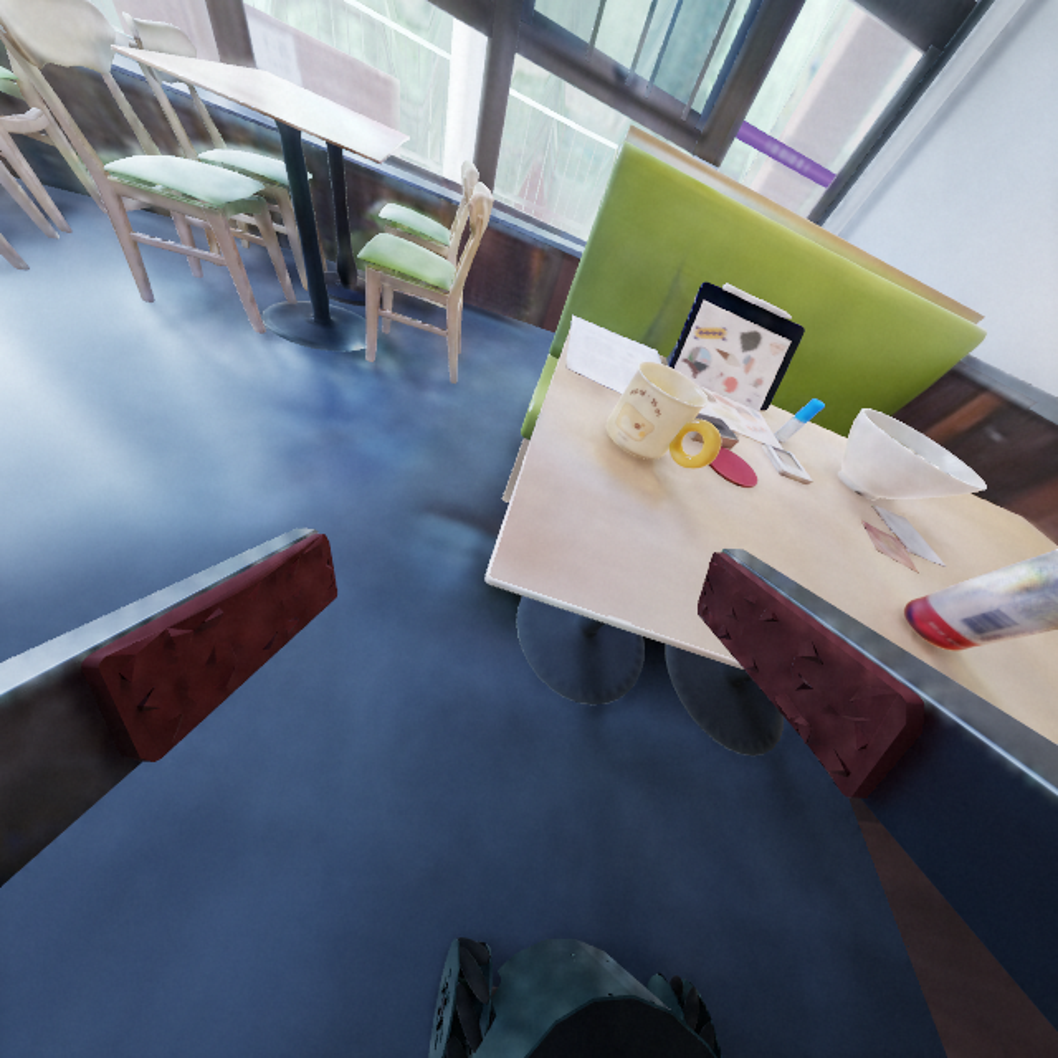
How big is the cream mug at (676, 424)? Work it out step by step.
Real size ≈ 13.7 cm
Endpoints: (621, 394), (720, 449)
Apparent size = √((720 − 621)² + (449 − 394)²) = 113 px
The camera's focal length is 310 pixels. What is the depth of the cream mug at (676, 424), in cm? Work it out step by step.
Depth = focal length × real size ÷ apparent size = 310 × 13.7 ÷ 113 = 37.6 cm
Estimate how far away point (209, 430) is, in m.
1.10
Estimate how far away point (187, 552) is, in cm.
85.3
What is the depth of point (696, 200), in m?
0.91
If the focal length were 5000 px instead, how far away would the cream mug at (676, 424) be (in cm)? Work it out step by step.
Depth = focal length × real size ÷ apparent size = 5000 × 13.7 ÷ 113 = 606.2 cm
